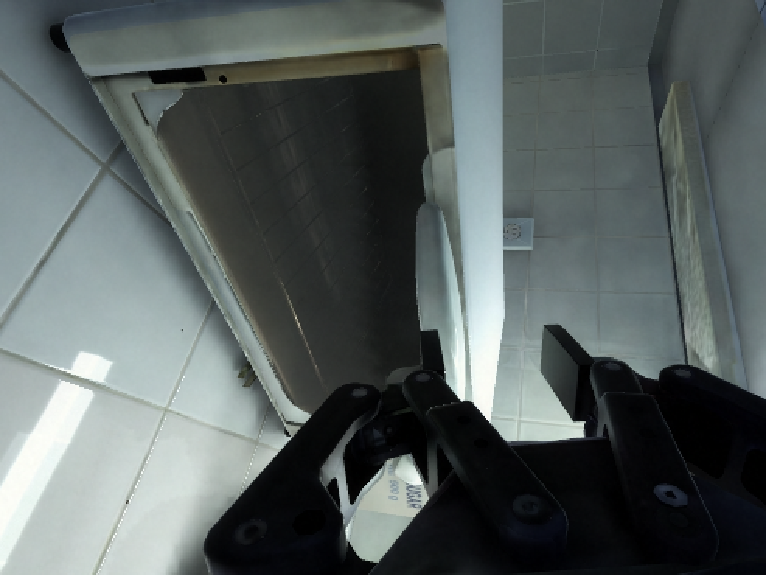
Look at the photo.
Is the toaster oven at 361,132 or the spot at pixel 64,418 nearer my end effector? Answer: toaster oven at 361,132
how much distance between gripper fingers and the spot at pixel 137,376
(Unit: centimeters) Answer: 23.1
